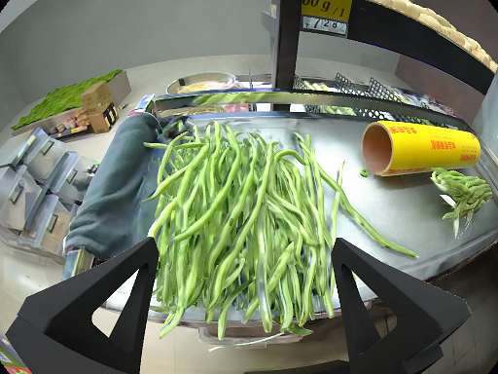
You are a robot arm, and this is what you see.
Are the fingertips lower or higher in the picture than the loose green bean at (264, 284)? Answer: Higher.
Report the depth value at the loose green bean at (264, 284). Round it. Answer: 17 cm.
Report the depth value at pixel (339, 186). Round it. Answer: 27 cm.
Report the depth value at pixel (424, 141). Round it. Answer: 25 cm.
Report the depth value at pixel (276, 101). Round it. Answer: 39 cm.
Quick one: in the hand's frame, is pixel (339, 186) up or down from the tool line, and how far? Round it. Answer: Down by 5 cm.
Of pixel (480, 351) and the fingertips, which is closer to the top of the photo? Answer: The fingertips.
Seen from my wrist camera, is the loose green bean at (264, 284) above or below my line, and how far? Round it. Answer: Down by 7 cm.
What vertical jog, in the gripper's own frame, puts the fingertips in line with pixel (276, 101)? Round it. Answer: Up by 4 cm.
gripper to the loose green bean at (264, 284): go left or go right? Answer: Right.
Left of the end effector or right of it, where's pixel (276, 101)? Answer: Right.
